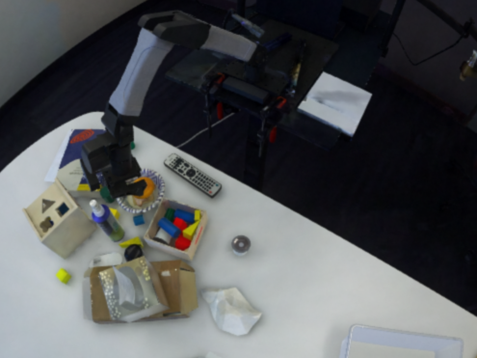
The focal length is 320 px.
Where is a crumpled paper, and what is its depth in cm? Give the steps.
Position in the image: (231, 313)
Endpoints: (207, 288), (250, 330)
Size in pixels = √((250 - 207)² + (330 - 288)²) = 60 px
Real size ≈ 15.3 cm
Depth = focal length · real size / size in pixels = 320 · 15.3 / 60 = 81.6 cm
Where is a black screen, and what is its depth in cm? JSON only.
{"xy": [312, 12], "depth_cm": 105.5}
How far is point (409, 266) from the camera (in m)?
1.676
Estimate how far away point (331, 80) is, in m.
0.986
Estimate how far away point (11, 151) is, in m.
1.850
